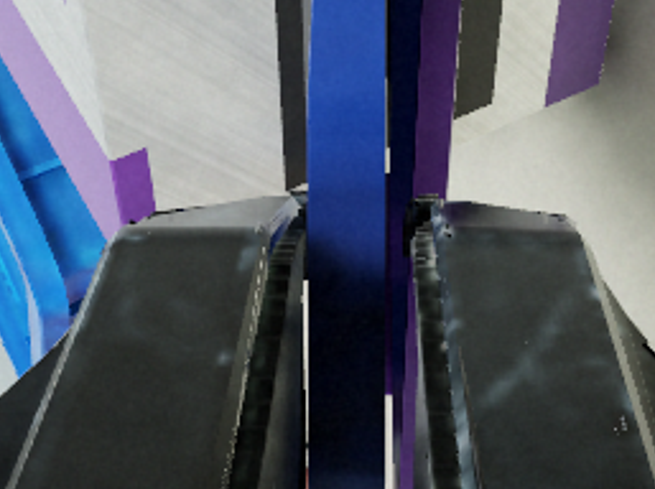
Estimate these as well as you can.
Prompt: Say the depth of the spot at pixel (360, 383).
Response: ~3.0 inches.

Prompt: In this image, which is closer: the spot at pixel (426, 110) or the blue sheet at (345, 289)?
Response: The blue sheet at (345, 289).

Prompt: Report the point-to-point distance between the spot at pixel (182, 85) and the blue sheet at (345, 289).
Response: ~4.3 inches.

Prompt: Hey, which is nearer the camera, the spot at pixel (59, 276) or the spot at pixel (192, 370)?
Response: The spot at pixel (192, 370).

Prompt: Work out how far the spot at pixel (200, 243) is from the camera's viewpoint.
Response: ~2.4 inches.

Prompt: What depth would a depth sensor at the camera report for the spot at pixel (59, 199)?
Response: ~20.8 inches.

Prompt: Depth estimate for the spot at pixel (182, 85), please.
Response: ~7.1 inches.

